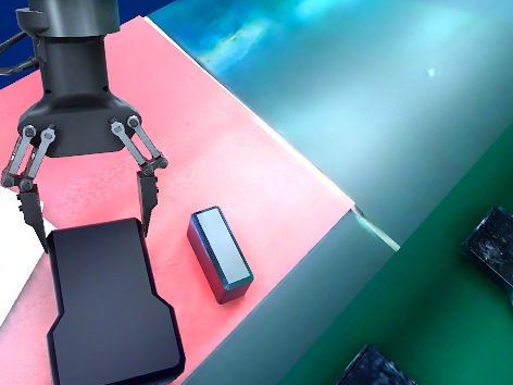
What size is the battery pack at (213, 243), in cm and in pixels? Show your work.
Physical size ≈ 9.2 cm
Edges: (198, 211), (239, 297)
Size in the image = sqrt((239 - 198)^2 + (297 - 211)^2) = 95 px
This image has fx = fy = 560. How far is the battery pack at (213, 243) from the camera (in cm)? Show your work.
Distance = focal length * physical size / size in the image = 560 * 9.2 / 95 = 54.2 cm
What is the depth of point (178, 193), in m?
0.601
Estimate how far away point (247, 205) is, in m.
0.615
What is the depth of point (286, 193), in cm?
63.5
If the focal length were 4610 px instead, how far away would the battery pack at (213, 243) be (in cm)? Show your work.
Distance = focal length * physical size / size in the image = 4610 * 9.2 / 95 = 446.4 cm
